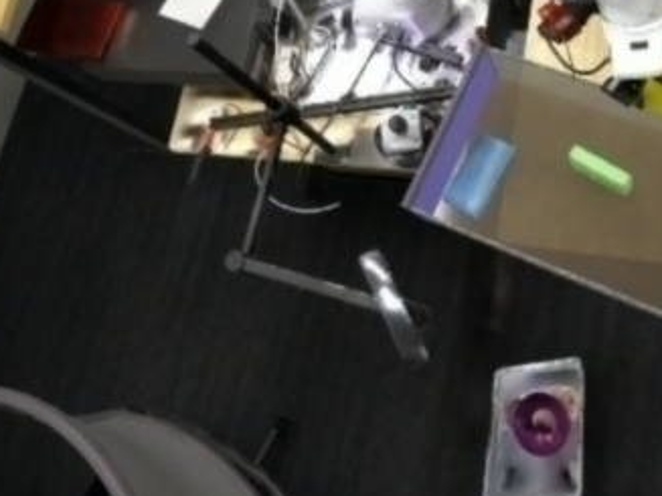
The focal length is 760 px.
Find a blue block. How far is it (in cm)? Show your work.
Pixel: (468, 193)
Endpoints: (460, 210), (499, 141)
Span in the image = √((499 - 460)² + (210 - 141)²) = 79 px
Actual span ≈ 13.2 cm
Distance from the camera = focal length · actual span / span in the image = 760 · 13.2 / 79 = 127.0 cm
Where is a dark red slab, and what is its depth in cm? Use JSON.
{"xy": [57, 31], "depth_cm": 175.6}
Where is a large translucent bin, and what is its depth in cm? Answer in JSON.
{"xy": [626, 245], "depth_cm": 117.3}
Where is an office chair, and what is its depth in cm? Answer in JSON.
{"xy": [136, 466], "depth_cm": 146.4}
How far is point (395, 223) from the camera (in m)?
2.395
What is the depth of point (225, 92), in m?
1.750
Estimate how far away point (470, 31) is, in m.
1.618
